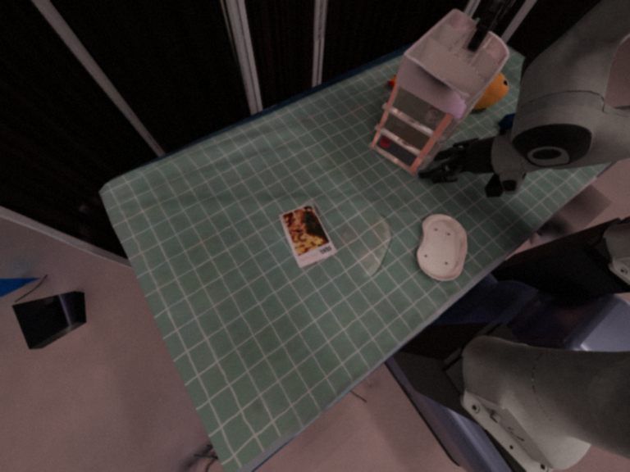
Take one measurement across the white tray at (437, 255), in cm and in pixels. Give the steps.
Physical size ≈ 11.0 cm
Edges: (419, 243), (466, 252)
Size in pixels = √((466 - 419)² + (252 - 243)²) = 48 px
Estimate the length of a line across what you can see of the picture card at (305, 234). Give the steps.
Physical size ≈ 9.1 cm
Edges: (288, 242), (323, 227)
Size in pixels = √((323 - 288)² + (242 - 227)²) = 38 px
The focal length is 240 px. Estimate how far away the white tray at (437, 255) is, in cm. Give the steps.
Distance = focal length × physical size / size in pixels = 240 × 11.0 / 48 = 55.0 cm
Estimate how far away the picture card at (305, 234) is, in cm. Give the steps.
Distance = focal length × physical size / size in pixels = 240 × 9.1 / 38 = 57.5 cm
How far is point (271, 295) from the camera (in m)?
0.504
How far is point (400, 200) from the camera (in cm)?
60.8
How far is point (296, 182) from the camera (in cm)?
61.2
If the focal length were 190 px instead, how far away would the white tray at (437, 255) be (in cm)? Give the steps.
Distance = focal length × physical size / size in pixels = 190 × 11.0 / 48 = 43.5 cm
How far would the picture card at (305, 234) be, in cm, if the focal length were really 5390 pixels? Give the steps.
Distance = focal length × physical size / size in pixels = 5390 × 9.1 / 38 = 1290.8 cm
